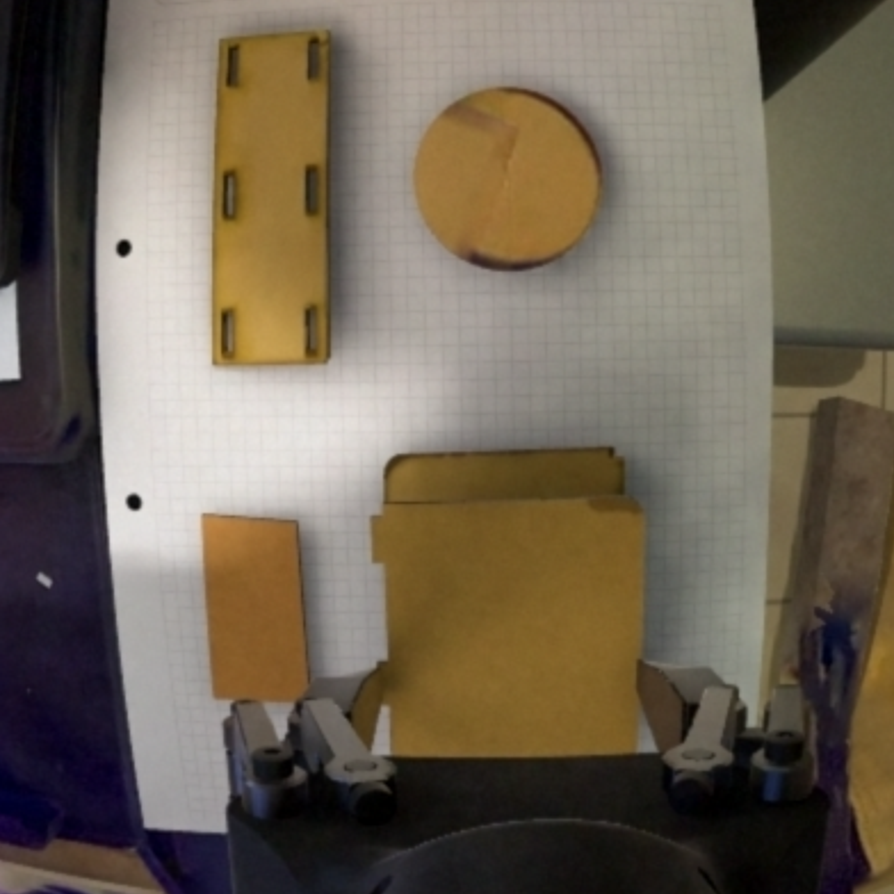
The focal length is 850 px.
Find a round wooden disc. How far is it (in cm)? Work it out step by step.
Position in the image: (516, 185)
Edge pixels: (412, 179), (602, 179)
Apparent span = 602 - 412 = 190 px
Physical span ≈ 5.6 cm
Depth = focal length × physical span / apparent span = 850 × 5.6 / 190 = 25.1 cm
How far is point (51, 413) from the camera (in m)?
0.237
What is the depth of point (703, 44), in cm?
24.9
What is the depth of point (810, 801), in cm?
10.7
